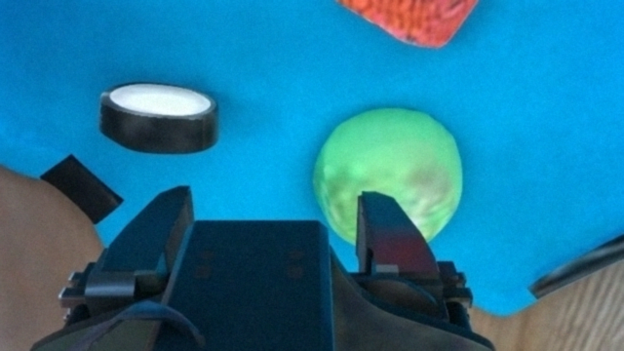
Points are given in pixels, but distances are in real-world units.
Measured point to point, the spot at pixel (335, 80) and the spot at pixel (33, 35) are 0.116 m apart.
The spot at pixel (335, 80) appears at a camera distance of 0.224 m.
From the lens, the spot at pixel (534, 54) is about 0.221 m away.
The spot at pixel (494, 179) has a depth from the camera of 0.245 m.
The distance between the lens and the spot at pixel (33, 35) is 0.220 m.
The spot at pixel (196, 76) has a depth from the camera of 0.226 m.
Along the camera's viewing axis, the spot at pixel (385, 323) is 0.122 m out.
